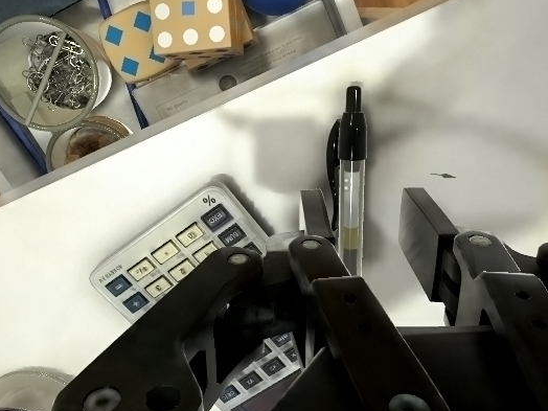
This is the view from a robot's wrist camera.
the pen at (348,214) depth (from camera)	192 millimeters.
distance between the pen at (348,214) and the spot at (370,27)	77 millimeters.
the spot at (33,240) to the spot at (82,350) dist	60 millimeters.
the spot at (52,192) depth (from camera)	200 millimeters.
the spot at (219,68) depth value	388 millimeters.
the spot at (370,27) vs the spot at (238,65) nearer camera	The spot at (370,27).
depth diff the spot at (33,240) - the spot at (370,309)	116 millimeters.
